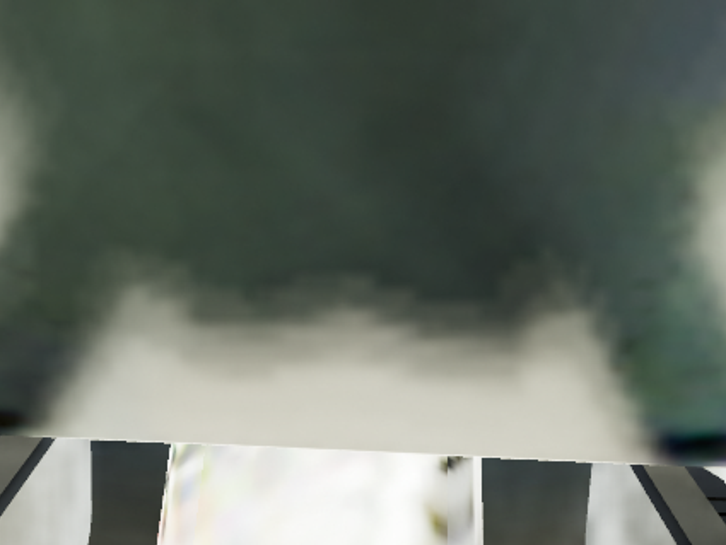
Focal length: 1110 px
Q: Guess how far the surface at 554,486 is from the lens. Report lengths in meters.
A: about 0.491 m
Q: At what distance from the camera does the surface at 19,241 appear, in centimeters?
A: about 5.8 cm
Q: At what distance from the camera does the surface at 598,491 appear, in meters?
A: about 0.146 m
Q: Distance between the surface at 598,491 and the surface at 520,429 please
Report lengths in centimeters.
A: about 7.6 cm
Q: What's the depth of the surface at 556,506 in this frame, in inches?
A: about 20.2 in
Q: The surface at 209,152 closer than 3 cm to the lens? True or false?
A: false
